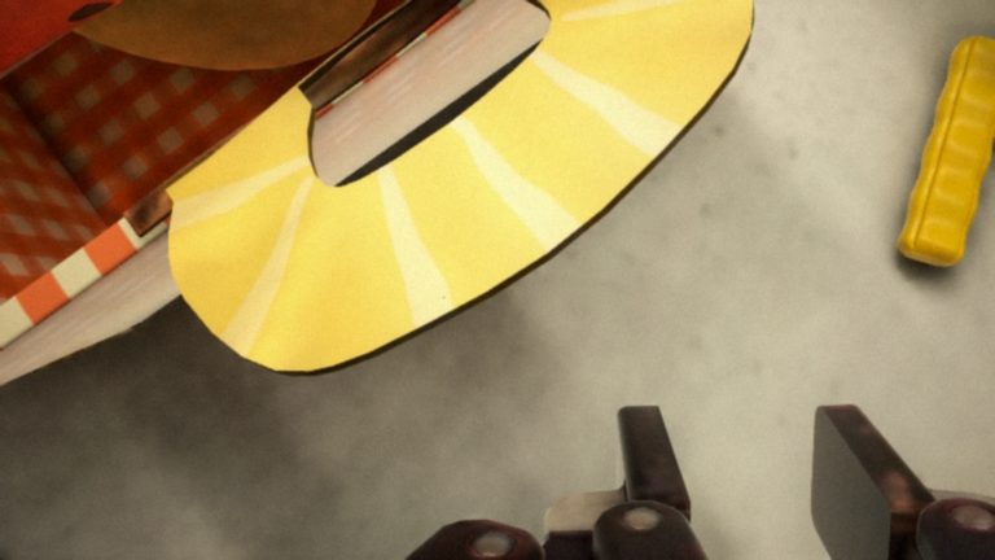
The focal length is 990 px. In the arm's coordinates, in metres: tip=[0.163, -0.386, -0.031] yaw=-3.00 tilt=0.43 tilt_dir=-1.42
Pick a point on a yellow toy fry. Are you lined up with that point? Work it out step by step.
Yellow toy fry: at (968, 83)
Where the gripper would land: (689, 457)
Error right in the picture ≈ 0.062 m
Error up in the picture ≈ 0.081 m
Picture right, in the arm's axes = (cos(yaw), sin(yaw)) = (cos(-3.00), sin(-3.00)) = (-0.990, -0.141)
Picture up, in the arm's axes = (-sin(yaw), cos(yaw)) = (0.141, -0.990)
Move = error right × picture right + error up × picture up = 0.062 × (-0.990, -0.141) + 0.081 × (0.141, -0.990) = (-0.050, -0.089) m
New position = tip + move = (0.163, -0.386) + (-0.050, -0.089) = (0.113, -0.475) m
Distance to move = √((-0.050)² + (-0.089)²) = 0.102 m
Lined up (within 0.02 m)? 0.102 ≥ 0.02, so no
